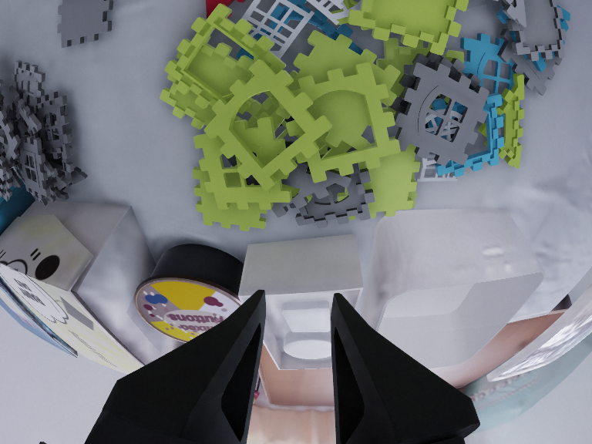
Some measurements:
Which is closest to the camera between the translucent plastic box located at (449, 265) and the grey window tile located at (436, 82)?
grey window tile
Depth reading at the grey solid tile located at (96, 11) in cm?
8.5
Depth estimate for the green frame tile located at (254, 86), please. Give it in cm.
11.0
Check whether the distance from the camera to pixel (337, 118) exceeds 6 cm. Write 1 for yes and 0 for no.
1
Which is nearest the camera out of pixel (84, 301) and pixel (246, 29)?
pixel (246, 29)
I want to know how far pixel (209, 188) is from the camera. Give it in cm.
15.1
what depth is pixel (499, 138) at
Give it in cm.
12.2
